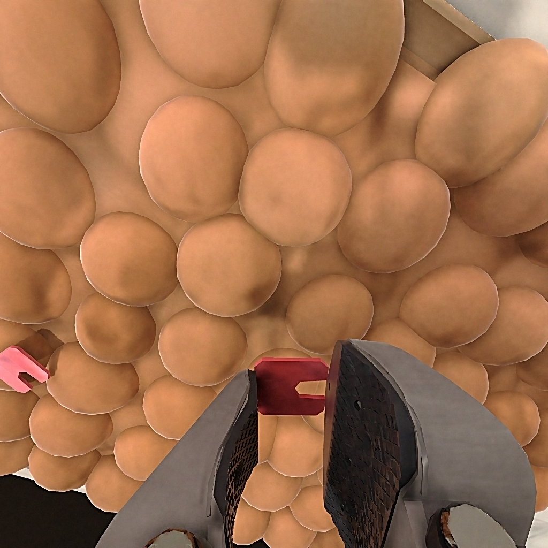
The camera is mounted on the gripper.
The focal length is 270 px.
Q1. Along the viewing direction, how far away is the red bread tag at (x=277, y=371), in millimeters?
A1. Around 83 mm.

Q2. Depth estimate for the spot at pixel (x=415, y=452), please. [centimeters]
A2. Around 4.1 cm.

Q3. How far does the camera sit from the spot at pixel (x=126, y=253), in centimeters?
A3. Around 11.0 cm.

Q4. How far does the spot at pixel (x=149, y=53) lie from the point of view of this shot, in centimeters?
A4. Around 9.4 cm.

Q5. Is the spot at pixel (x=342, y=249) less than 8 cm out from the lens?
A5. No.

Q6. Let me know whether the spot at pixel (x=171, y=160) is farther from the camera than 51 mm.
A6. Yes.

